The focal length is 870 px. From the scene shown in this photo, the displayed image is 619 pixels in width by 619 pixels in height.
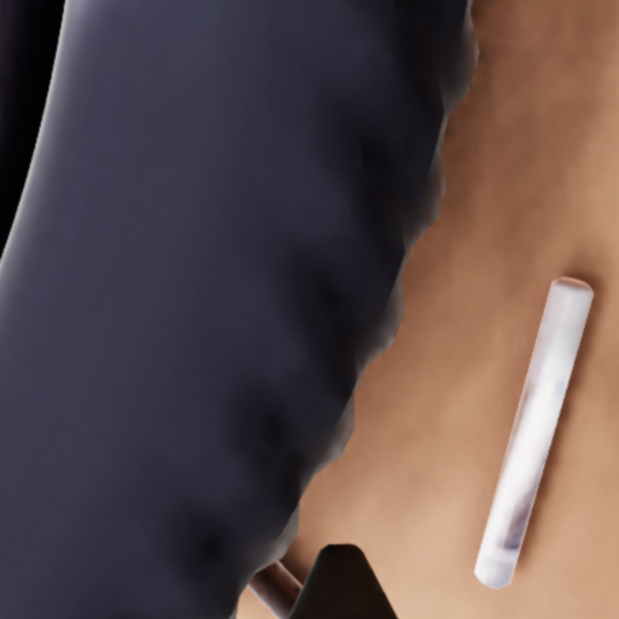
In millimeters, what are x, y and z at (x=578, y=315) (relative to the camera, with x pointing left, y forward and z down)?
(-47, 151, 1)

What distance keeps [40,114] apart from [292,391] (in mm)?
50

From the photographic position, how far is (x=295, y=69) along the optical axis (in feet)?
0.289

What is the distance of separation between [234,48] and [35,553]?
6.0 centimetres

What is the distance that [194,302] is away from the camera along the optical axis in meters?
0.093

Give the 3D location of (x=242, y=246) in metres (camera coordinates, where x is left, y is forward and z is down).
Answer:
(0.007, 0.092, -0.007)

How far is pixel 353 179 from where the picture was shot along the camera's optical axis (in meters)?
0.091

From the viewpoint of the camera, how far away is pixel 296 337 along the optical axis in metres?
0.095

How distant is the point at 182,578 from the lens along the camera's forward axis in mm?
102

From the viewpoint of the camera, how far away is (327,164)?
0.091 meters

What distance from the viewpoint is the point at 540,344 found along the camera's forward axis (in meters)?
0.156

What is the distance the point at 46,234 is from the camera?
0.098m

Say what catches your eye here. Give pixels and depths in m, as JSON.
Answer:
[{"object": "short metal rod", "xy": [550, 380], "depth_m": 0.156}]

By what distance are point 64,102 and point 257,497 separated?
0.167 ft

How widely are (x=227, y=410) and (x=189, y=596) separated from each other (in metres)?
0.026
